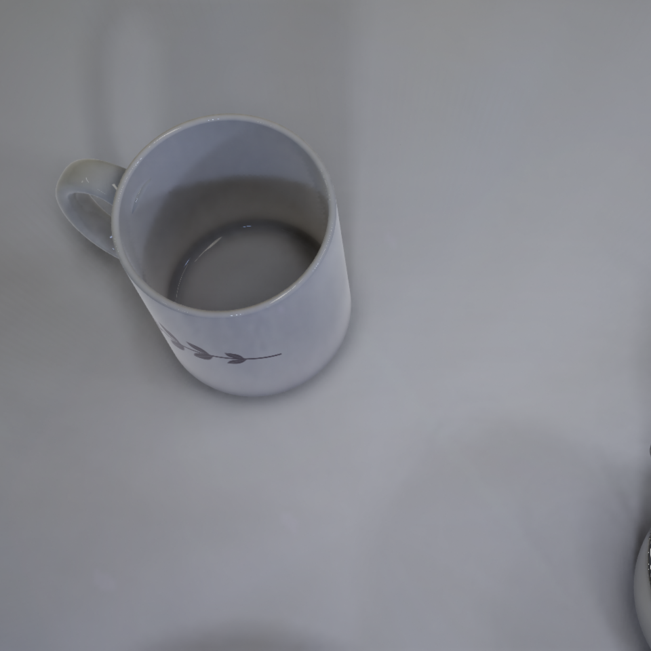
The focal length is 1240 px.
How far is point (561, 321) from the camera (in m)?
0.53
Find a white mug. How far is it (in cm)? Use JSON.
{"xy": [226, 255], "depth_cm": 53.8}
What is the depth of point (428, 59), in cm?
57.8
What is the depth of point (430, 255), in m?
0.54
